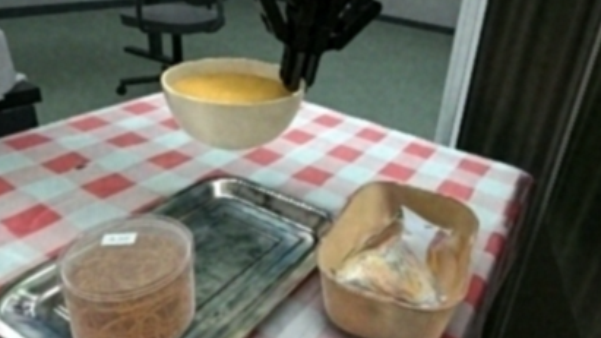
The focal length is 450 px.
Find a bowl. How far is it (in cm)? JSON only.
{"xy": [209, 126], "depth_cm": 34.1}
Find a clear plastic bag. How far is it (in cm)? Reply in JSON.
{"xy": [380, 262], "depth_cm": 34.4}
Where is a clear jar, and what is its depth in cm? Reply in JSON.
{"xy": [111, 334], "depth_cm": 29.1}
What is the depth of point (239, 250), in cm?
42.2
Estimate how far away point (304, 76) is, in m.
0.40
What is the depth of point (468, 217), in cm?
43.5
